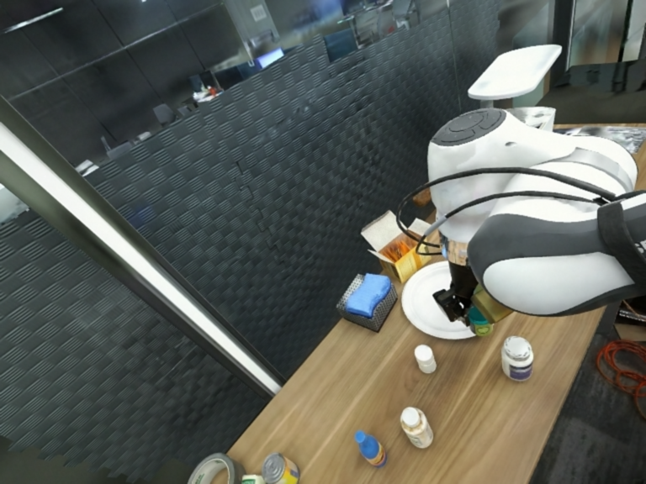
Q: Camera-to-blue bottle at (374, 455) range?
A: 50.2 cm.
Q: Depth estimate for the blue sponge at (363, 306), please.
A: 69.4 cm.
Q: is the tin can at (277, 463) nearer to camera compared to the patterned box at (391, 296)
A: Yes.
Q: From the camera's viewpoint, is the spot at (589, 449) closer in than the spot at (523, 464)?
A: No.
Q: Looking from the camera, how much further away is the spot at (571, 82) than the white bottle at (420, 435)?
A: 91.9 cm.
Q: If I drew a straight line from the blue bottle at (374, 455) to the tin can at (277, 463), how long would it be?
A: 17.4 cm.
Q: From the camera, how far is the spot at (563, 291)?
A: 22.2 cm.
